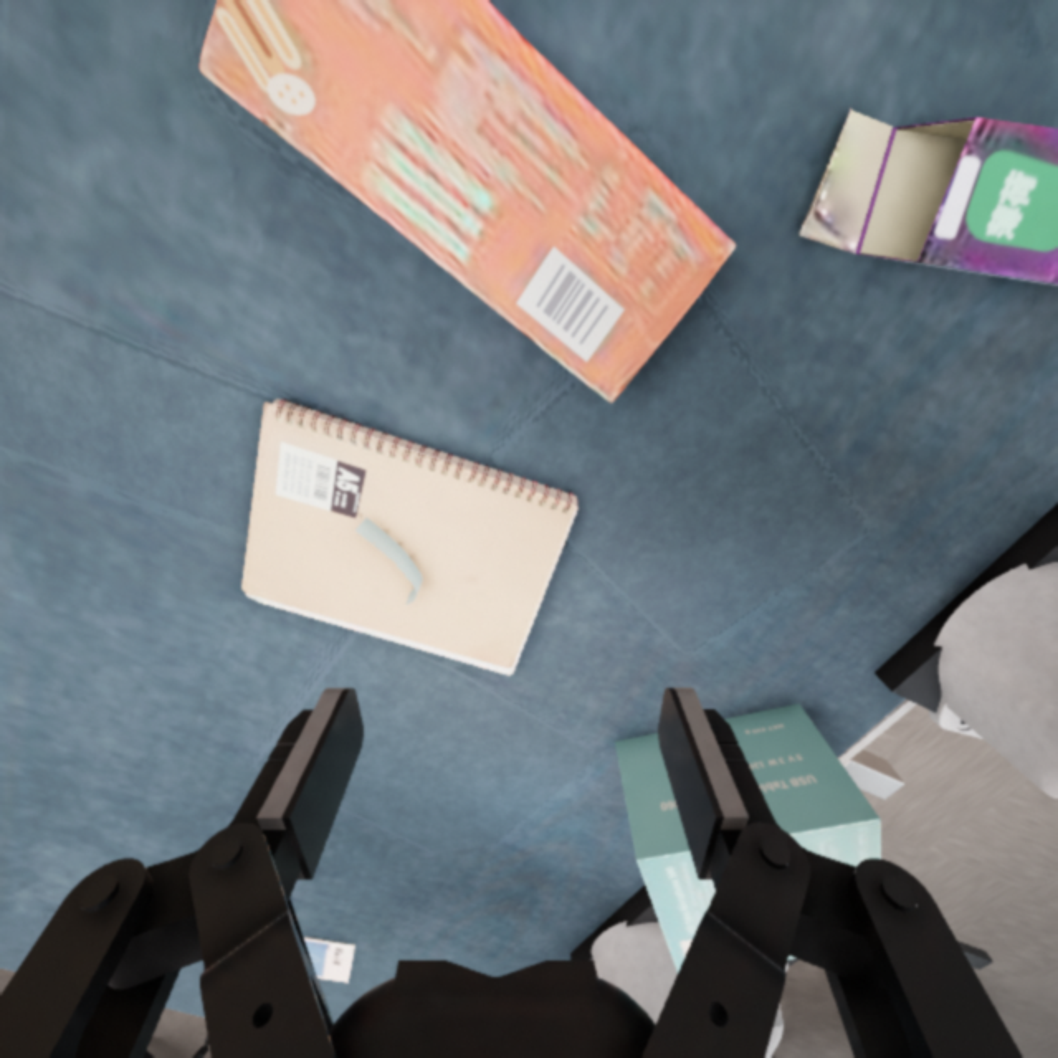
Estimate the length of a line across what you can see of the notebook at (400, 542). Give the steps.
Physical size ≈ 21.0 cm
Endpoints: (253, 494), (545, 589)
Size in pixels = √((545 - 253)² + (589 - 494)²) = 307 px
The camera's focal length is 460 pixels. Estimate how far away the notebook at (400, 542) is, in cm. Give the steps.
Distance from the camera = focal length × physical size / size in pixels = 460 × 21.0 / 307 = 31.5 cm
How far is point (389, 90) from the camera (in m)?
0.19
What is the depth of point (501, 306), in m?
0.23
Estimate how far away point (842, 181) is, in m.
0.24
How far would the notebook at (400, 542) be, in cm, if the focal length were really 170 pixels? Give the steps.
Distance from the camera = focal length × physical size / size in pixels = 170 × 21.0 / 307 = 11.6 cm
